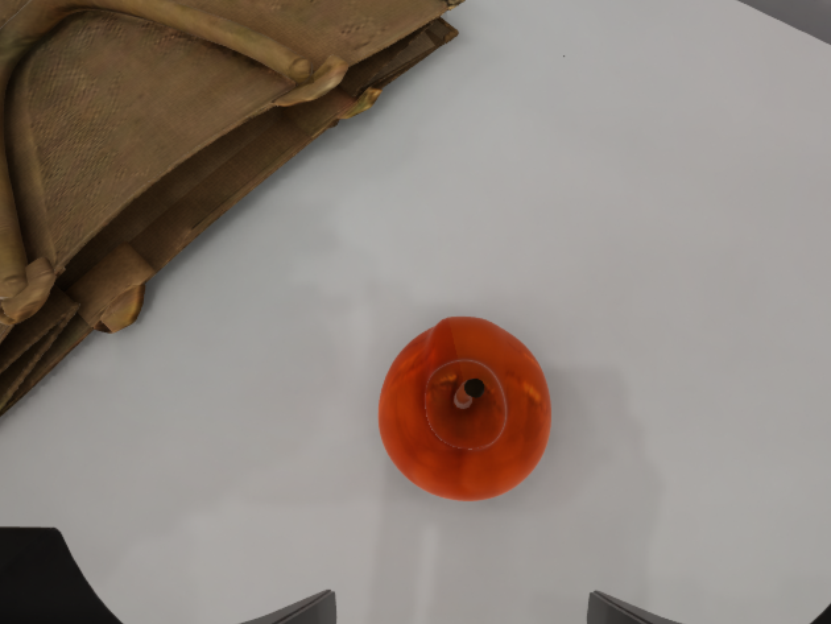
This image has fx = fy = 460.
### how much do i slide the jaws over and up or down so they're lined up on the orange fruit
Needs 0.2 in to the left and 1.7 in up to point at the orange fruit.

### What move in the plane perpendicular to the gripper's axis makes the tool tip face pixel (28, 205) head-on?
8.6 in to the left and 4.0 in up.

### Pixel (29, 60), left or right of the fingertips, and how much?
Around 9.7 in to the left.

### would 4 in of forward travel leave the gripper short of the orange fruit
no

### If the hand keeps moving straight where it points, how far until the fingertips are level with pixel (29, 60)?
I'd say 7.1 in.

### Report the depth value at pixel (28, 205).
That's 9.1 in.

